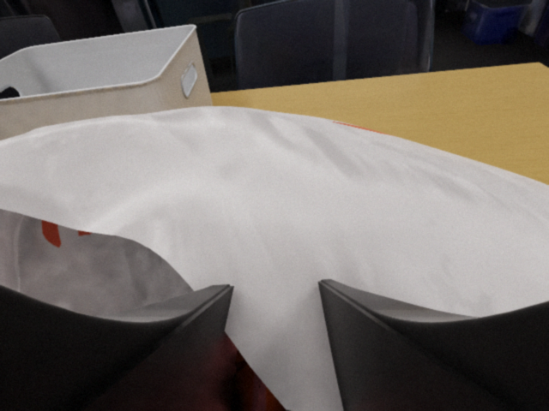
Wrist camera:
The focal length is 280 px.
Q1. Which one is closer to the lens, the spot at column 233, row 139 or the spot at column 456, row 134, in this image?
A1. The spot at column 233, row 139 sits closer.

Q2. Can you see whether the spot at column 202, row 85 or the spot at column 310, row 199 is farther from the camera?
A2. That would be the spot at column 202, row 85.

Q3. Please tell me the depth of the spot at column 297, row 184 as seen from the camera. Answer in mm.
A3. It's 113 millimeters away.

Q4. What's the range from the camera to the spot at column 167, row 78, in mm?
A4. Maybe 404 millimeters.

